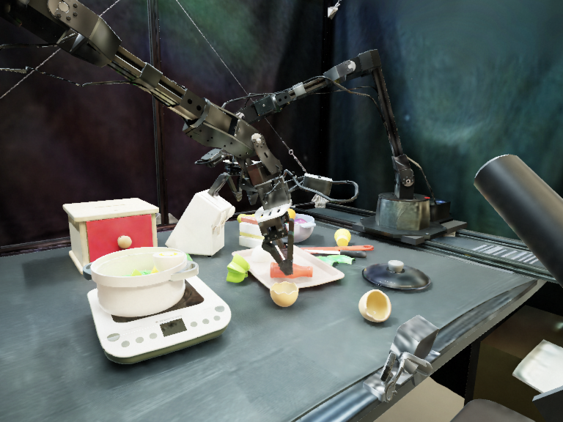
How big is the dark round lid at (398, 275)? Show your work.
Physical size ≈ 11.7 cm
Opposite edges: (363, 269), (430, 282)
Size in the image = √((430 − 363)² + (282 − 269)²) = 68 px
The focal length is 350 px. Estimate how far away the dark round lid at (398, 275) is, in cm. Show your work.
Depth = focal length × physical size ÷ size in the image = 350 × 11.7 ÷ 68 = 60.2 cm
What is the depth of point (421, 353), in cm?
38.9
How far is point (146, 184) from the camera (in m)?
0.928
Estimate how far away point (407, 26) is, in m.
1.007
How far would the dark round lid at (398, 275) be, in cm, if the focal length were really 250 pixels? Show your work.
Depth = focal length × physical size ÷ size in the image = 250 × 11.7 ÷ 68 = 43.0 cm
